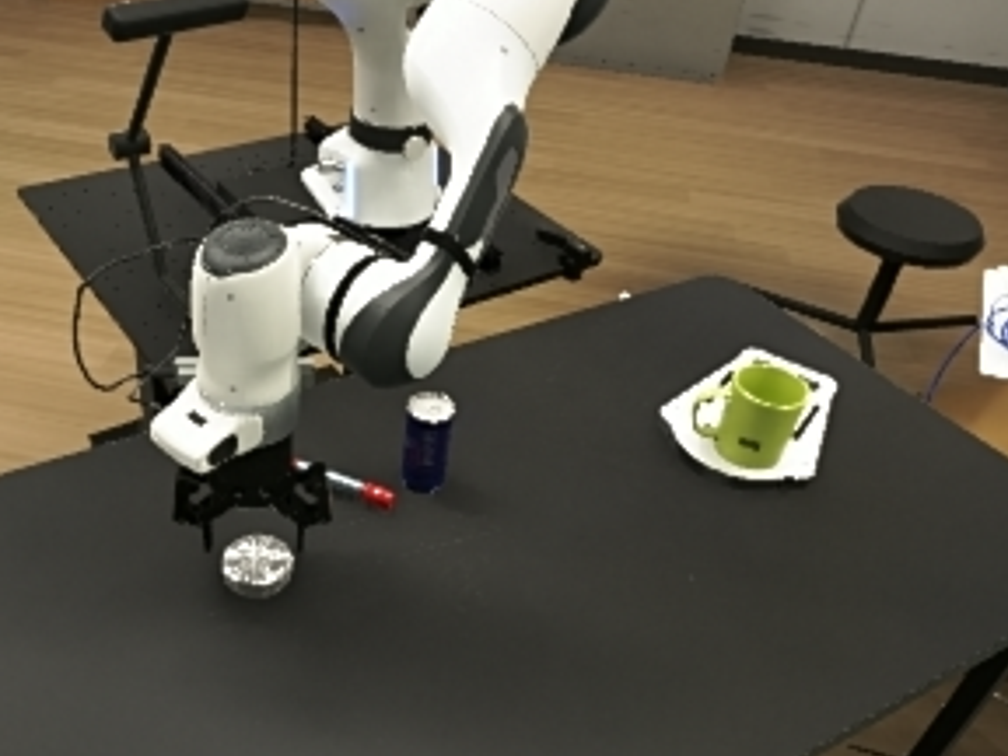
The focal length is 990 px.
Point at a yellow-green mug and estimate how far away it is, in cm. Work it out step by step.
Pixel: (775, 418)
Edges: (723, 458), (770, 364)
Apparent size = sqrt((770 - 723)**2 + (458 - 364)**2) = 105 px
Real size ~ 12.2 cm
Distance = focal length * real size / apparent size = 990 * 12.2 / 105 = 115.0 cm
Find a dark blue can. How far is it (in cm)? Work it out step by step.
Pixel: (421, 467)
Edges: (422, 493), (432, 392)
Apparent size = sqrt((432 - 422)**2 + (493 - 392)**2) = 101 px
Real size ~ 11.6 cm
Distance = focal length * real size / apparent size = 990 * 11.6 / 101 = 113.7 cm
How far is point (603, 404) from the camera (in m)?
1.274
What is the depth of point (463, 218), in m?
0.795
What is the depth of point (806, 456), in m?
1.184
